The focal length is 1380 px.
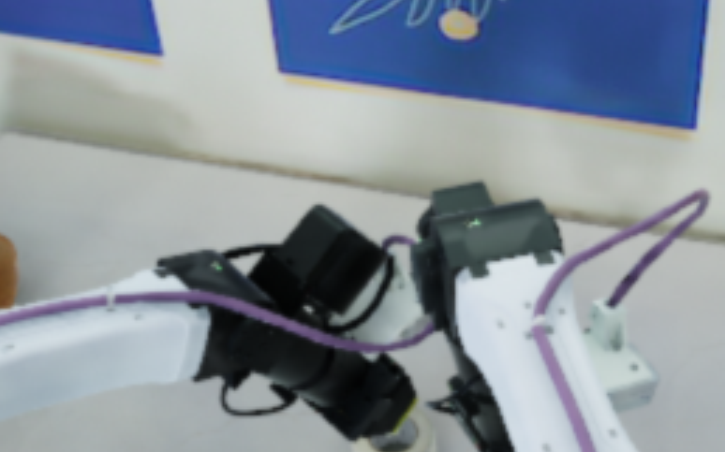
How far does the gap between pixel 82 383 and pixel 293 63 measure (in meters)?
0.578

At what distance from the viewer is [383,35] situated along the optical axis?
131.8 centimetres

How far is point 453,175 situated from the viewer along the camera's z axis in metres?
1.422

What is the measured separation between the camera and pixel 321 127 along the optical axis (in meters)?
1.432

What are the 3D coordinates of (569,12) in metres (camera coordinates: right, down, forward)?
(0.187, -0.193, 1.231)

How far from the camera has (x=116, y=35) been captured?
56.25 inches

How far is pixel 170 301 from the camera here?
2.943ft

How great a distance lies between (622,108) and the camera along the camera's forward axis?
4.232 ft

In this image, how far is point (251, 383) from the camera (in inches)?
50.52

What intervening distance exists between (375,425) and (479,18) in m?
0.399

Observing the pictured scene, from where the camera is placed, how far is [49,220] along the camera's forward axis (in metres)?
1.461

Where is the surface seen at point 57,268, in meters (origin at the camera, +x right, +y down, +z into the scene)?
(-0.302, 0.040, 1.411)

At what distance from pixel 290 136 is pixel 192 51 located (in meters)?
0.135

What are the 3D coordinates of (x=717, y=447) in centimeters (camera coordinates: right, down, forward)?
(30.5, 19.0, 118.4)

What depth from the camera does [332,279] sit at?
99.0 centimetres
